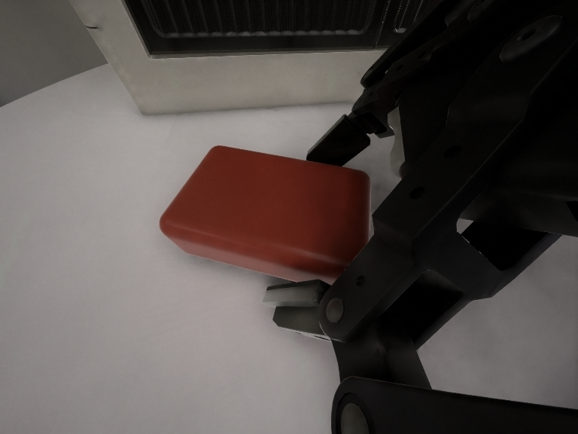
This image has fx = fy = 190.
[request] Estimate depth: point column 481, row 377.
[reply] Roughly 85 millimeters.
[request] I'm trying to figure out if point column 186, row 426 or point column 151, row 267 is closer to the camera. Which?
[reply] Point column 186, row 426.
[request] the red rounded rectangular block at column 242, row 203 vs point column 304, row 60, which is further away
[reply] Point column 304, row 60.
